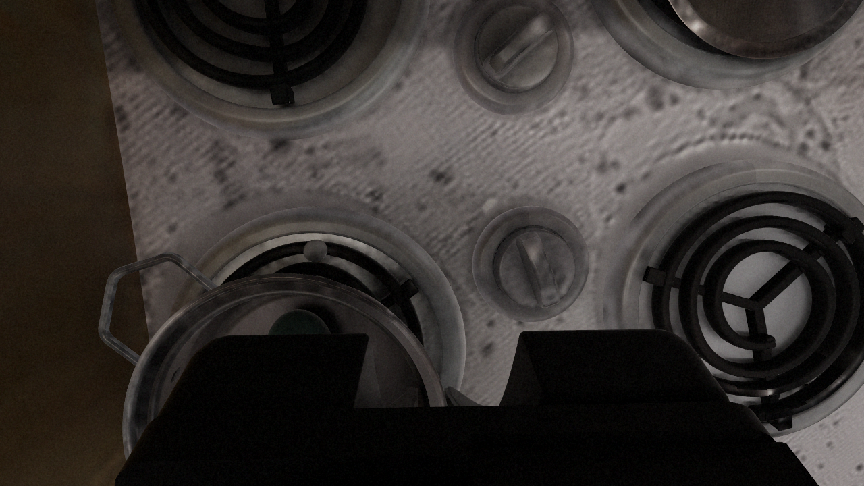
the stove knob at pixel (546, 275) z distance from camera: 19.0 centimetres
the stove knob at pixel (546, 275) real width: 3.6 centimetres
